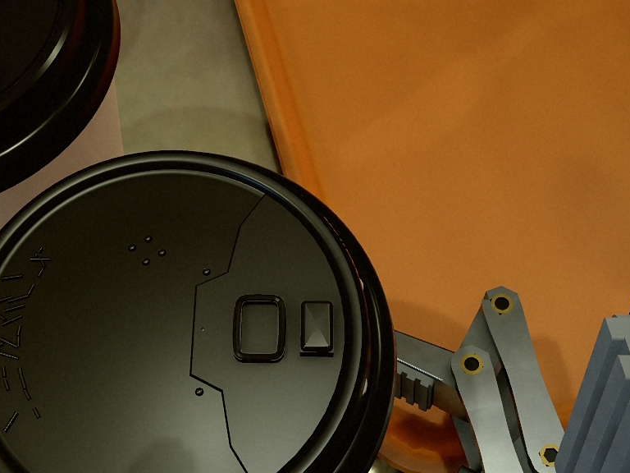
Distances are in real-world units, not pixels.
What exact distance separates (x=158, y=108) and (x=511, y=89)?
14.1 cm

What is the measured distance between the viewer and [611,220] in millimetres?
348

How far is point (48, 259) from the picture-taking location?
18.1 cm

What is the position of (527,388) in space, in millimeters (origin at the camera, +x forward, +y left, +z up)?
(250, -57, -41)

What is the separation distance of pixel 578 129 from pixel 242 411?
0.240 metres

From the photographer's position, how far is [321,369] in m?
0.172

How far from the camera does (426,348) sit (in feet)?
0.860

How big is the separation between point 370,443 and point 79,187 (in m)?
0.077

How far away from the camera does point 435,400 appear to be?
0.273 metres

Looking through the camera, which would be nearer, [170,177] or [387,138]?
[170,177]

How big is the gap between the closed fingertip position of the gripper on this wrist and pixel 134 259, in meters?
0.088

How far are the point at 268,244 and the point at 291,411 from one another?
0.034 meters

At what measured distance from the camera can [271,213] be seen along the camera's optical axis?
18.6 cm

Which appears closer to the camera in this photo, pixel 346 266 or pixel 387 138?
pixel 346 266

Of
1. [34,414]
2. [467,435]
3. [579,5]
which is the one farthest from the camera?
[579,5]

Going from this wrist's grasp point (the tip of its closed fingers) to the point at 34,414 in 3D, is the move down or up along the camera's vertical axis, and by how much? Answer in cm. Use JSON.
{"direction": "down", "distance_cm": 2.7}

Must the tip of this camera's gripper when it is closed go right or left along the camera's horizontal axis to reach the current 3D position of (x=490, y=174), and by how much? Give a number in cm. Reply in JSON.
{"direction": "right", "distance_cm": 8.4}

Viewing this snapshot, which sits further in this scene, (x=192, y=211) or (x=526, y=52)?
(x=526, y=52)

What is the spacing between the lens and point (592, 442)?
8.2cm

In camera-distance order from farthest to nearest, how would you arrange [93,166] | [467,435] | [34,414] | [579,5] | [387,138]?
[579,5]
[387,138]
[467,435]
[93,166]
[34,414]

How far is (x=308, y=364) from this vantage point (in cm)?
17.2

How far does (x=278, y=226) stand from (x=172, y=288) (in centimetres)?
2.4

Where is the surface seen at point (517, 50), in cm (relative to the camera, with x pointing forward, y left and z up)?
(38.1, -8.2, 7.6)

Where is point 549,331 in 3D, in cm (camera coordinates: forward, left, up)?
(32.8, -8.2, -3.3)

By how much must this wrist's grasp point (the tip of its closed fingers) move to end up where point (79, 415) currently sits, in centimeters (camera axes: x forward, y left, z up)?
(7.3, 2.6, -2.7)

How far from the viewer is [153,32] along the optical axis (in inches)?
15.13

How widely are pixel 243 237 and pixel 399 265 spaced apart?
16.1cm
